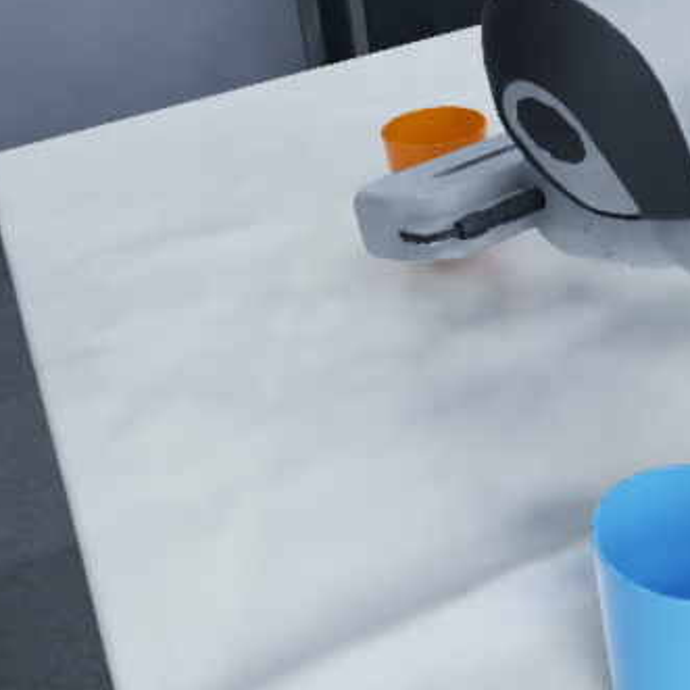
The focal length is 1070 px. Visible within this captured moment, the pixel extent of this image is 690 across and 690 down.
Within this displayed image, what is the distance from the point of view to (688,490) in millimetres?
360

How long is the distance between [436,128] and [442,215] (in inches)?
7.89

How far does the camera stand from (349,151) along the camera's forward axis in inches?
33.64

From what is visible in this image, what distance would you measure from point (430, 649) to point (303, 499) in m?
0.116

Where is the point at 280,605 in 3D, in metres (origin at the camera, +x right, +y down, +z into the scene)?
(-0.027, 0.111, 0.447)

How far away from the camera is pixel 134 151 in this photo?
923mm

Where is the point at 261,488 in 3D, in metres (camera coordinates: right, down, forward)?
(-0.040, 0.070, 0.514)

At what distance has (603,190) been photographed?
1.336 feet

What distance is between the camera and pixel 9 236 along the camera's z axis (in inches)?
31.96

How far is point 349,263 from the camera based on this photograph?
69.5cm

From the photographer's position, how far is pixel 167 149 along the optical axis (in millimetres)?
915

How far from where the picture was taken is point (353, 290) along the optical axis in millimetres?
666

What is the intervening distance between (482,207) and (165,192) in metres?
0.395

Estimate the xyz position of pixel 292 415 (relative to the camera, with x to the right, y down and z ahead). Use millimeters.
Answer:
(-27, 38, 562)

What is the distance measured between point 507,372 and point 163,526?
7.77 inches

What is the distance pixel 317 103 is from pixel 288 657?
2.075ft

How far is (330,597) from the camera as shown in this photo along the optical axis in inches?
17.60
